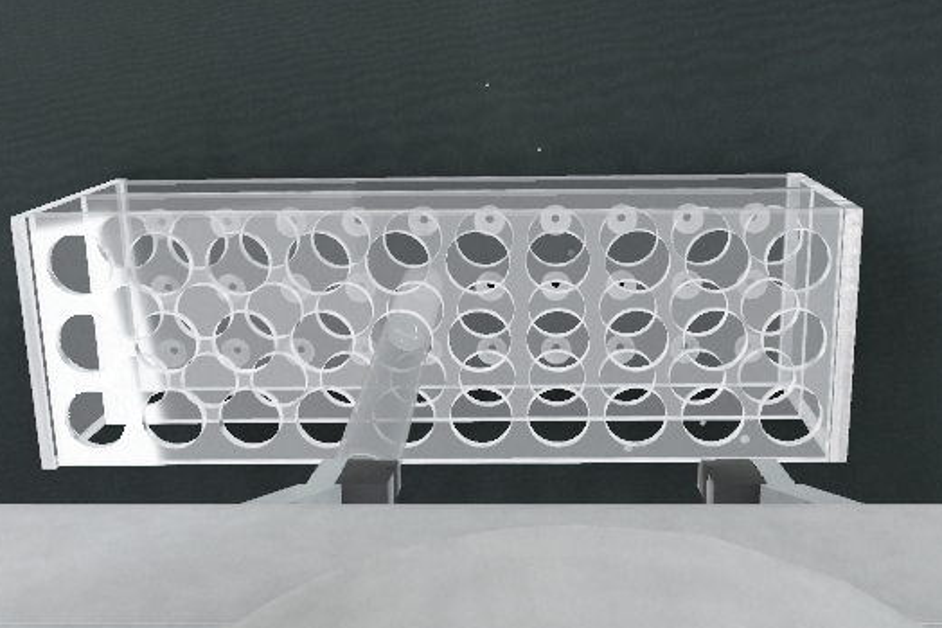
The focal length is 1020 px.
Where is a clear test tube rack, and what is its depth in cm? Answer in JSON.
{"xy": [279, 245], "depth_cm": 30.4}
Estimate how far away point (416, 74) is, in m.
0.36
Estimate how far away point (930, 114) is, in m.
0.37
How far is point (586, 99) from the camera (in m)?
0.37
